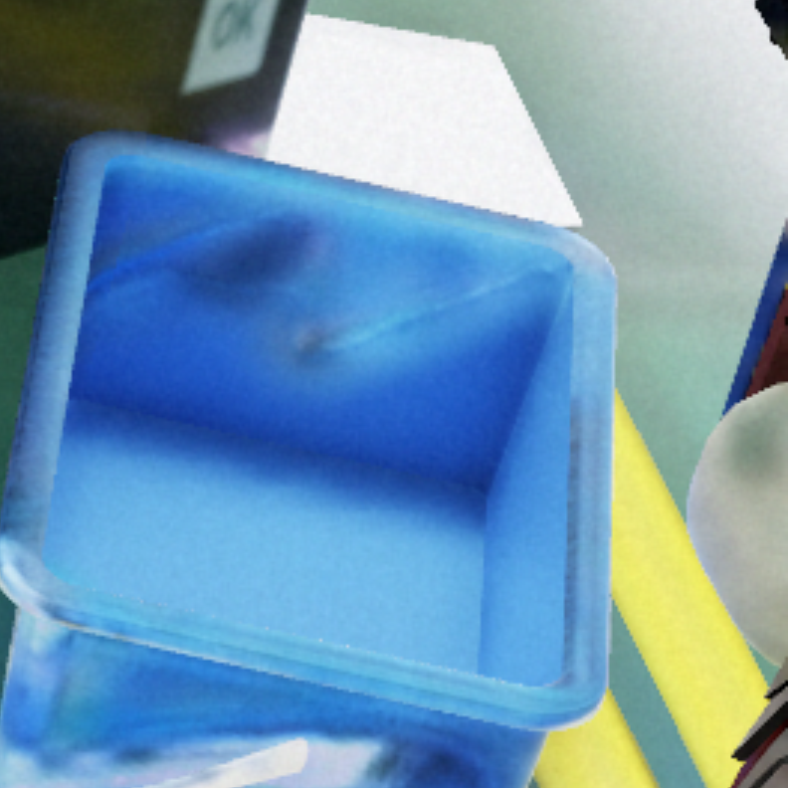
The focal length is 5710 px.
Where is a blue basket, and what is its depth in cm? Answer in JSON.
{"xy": [428, 443], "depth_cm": 103.7}
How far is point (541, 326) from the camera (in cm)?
102.0
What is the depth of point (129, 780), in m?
0.925
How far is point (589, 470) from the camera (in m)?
0.956
